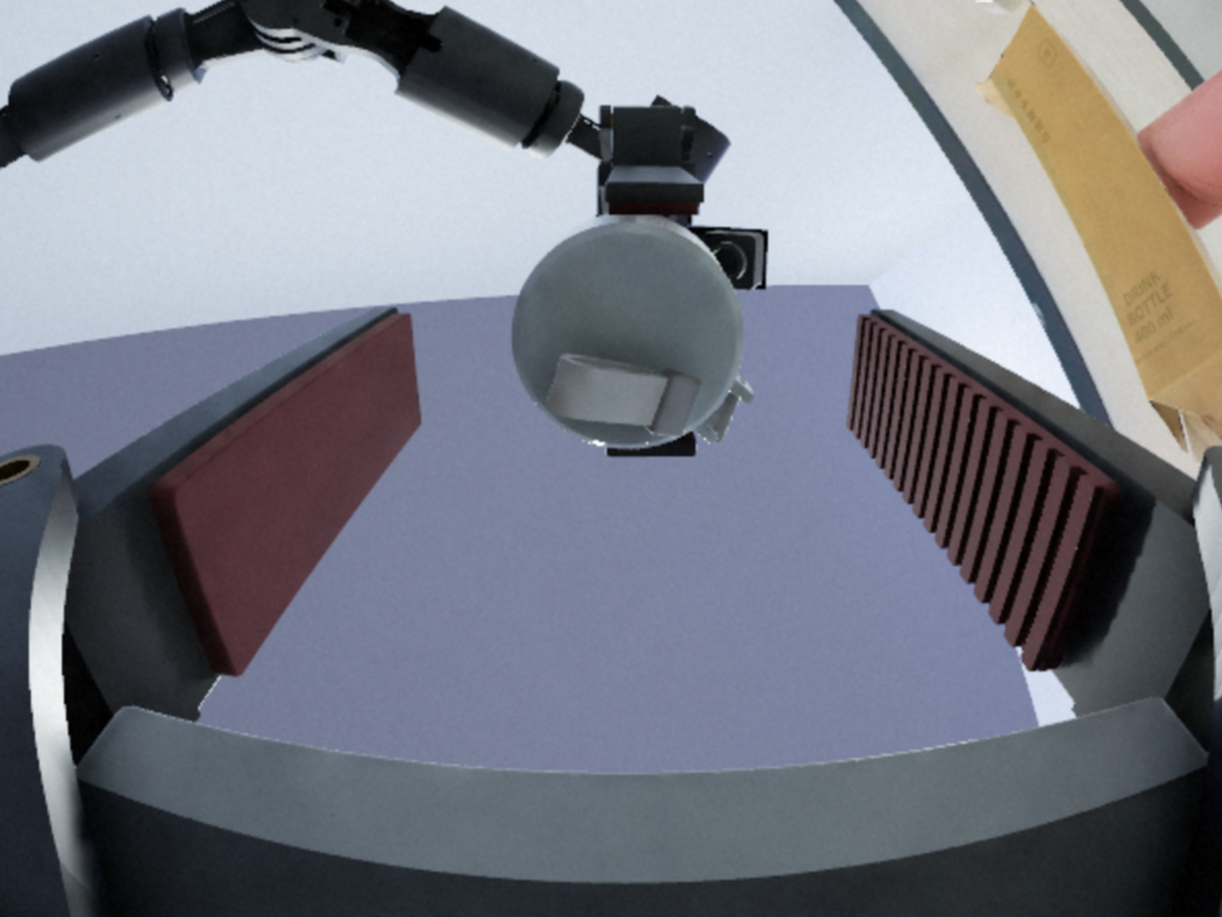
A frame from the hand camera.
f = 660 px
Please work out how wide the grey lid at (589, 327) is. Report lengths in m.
0.051m
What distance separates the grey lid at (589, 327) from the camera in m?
0.141m
